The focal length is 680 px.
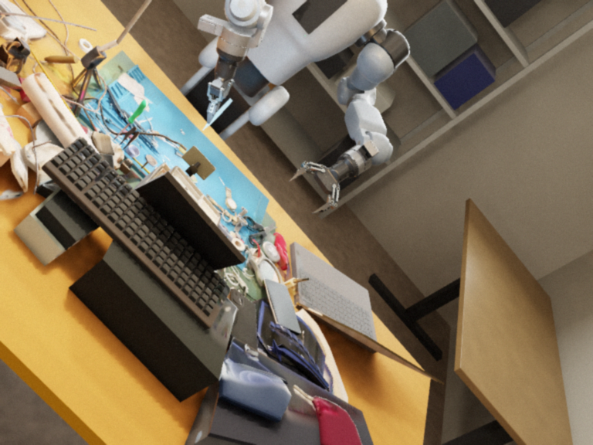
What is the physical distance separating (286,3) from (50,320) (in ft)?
3.464

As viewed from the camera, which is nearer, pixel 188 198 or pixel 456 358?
pixel 188 198

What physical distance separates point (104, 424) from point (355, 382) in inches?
32.17

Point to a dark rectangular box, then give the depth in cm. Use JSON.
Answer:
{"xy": [151, 324], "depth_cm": 122.6}

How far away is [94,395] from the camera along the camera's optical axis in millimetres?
1158

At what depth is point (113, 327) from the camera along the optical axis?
1254 millimetres

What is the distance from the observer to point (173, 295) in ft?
4.147

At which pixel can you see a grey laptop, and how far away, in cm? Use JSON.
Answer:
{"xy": [341, 315], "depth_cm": 189.5}

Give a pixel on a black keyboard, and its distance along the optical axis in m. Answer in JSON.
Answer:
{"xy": [102, 196], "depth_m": 1.245}

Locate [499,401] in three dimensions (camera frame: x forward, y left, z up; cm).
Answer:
(248.5, -74.0, -65.0)

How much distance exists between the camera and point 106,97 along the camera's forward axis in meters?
1.637

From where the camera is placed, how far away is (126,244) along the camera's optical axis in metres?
1.234

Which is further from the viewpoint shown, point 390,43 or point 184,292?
point 390,43

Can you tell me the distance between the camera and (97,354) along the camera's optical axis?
3.968ft

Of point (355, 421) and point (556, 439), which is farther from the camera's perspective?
point (556, 439)

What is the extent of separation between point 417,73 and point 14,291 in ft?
8.728

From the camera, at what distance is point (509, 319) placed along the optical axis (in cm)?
307.0

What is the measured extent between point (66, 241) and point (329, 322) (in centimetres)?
80.7

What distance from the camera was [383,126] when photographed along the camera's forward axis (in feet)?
6.656

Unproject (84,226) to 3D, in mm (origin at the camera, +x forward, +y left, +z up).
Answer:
(1233, 382, -8)
